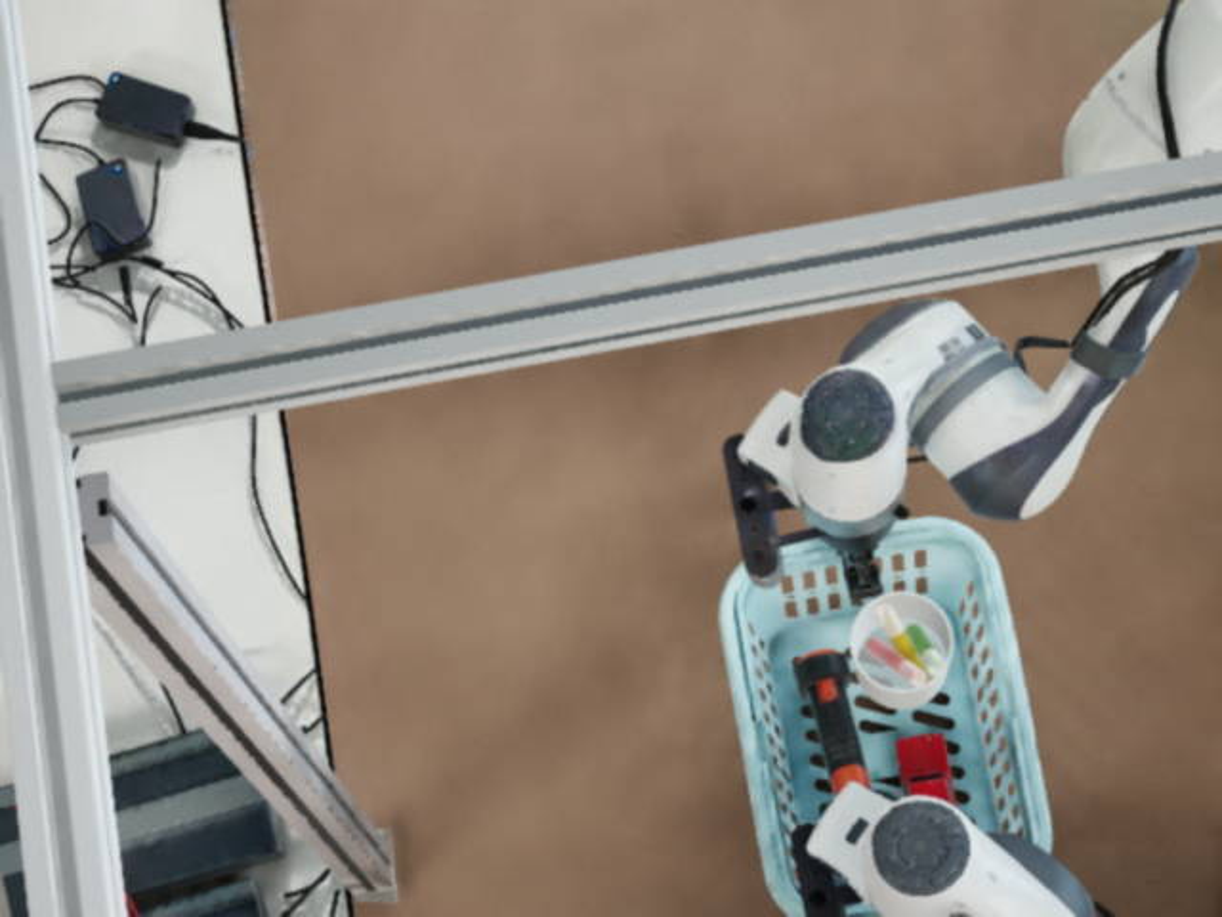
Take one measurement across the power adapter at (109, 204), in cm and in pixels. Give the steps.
Real size ≈ 5.4 cm
Endpoints: (84, 212), (139, 195)
Size in pixels = √((139 − 84)² + (212 − 195)²) = 58 px
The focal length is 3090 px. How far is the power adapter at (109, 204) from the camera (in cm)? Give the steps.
Distance from the camera = focal length × real size / size in pixels = 3090 × 5.4 / 58 = 287.7 cm
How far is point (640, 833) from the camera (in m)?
2.719
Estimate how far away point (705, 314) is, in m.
1.558
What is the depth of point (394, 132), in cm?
292.3
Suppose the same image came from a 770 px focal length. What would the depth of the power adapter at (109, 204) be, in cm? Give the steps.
Distance from the camera = focal length × real size / size in pixels = 770 × 5.4 / 58 = 71.7 cm
